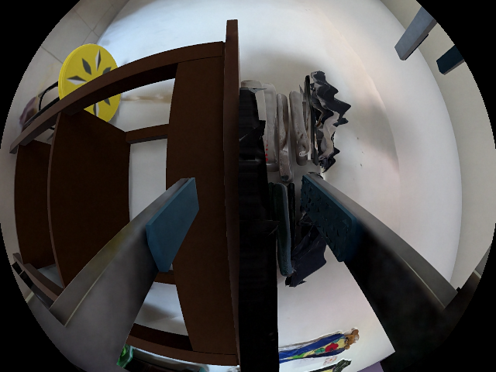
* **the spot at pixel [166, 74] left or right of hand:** left
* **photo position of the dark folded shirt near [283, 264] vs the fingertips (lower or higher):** lower
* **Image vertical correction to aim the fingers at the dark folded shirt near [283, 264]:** down
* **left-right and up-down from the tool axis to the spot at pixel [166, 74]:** 13cm to the left; 14cm up
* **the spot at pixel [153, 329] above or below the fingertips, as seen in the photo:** below
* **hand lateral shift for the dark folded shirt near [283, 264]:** 8cm to the right
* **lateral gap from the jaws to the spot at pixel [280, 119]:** 8cm to the right
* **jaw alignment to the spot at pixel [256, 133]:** 1cm to the right; 3cm up
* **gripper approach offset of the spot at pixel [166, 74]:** 18cm
